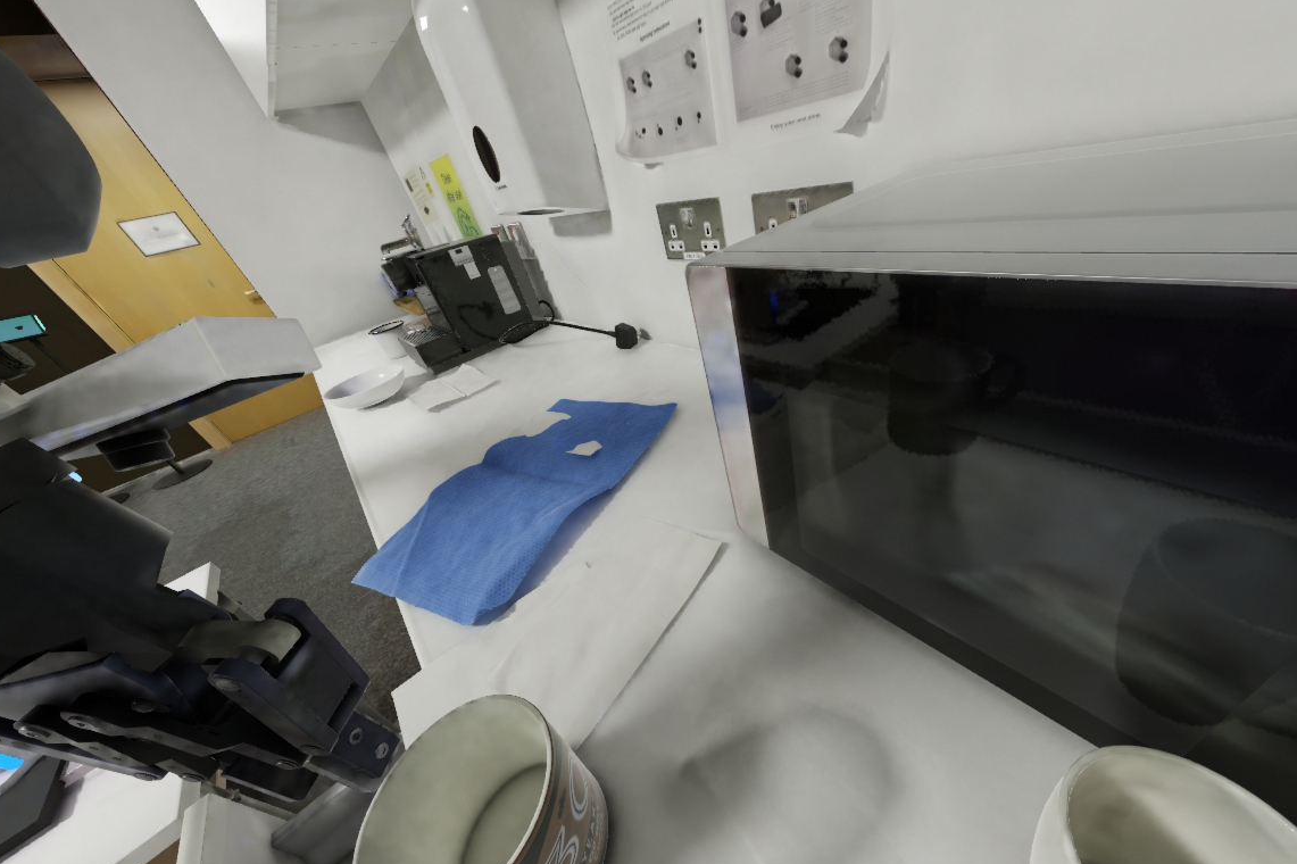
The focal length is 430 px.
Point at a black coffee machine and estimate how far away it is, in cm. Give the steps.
Location: (472, 305)
Opposite edges: (424, 311), (527, 273)
Size in the image = √((527 - 424)² + (311 - 273)²) = 110 px
Physical size ≈ 27.2 cm
Distance = focal length × physical size / size in the image = 430 × 27.2 / 110 = 106.3 cm
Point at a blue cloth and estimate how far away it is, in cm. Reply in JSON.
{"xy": [509, 492], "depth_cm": 54.4}
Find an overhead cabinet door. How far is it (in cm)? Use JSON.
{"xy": [251, 7], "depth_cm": 78.0}
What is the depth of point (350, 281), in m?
1.60
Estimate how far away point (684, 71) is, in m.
0.54
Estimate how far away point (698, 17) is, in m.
0.49
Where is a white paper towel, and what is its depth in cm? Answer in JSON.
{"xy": [477, 659], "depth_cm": 36.3}
